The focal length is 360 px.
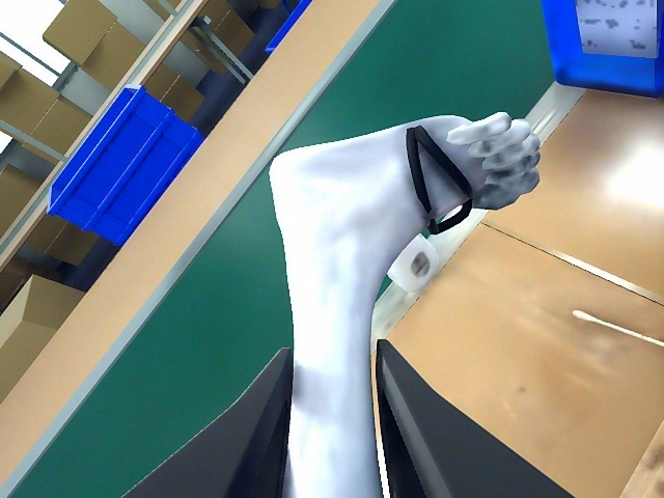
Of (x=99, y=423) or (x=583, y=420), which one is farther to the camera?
(x=99, y=423)

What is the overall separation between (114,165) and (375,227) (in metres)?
1.80

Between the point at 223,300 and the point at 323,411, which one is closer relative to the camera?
the point at 323,411

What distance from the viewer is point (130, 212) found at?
5.505ft

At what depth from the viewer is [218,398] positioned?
0.49 m

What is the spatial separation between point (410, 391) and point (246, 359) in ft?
1.50

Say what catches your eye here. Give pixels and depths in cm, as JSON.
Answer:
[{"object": "white cotton swab", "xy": [578, 312], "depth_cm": 27.4}, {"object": "white toy leg", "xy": [339, 199], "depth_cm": 10.8}]

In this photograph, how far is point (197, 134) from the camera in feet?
5.59

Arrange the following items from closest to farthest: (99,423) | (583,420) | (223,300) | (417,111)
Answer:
1. (583,420)
2. (417,111)
3. (223,300)
4. (99,423)

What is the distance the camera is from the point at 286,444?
99 millimetres

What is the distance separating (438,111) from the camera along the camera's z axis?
0.49m

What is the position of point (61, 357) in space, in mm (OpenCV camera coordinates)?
(-695, 279, 922)

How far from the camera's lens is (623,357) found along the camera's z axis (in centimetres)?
25.2

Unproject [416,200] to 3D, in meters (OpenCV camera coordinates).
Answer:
(0.025, -0.014, 0.107)

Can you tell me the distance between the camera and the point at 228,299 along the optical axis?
1.932ft

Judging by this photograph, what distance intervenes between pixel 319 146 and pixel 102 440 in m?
0.75

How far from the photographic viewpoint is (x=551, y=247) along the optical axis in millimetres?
314

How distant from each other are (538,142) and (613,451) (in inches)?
9.50
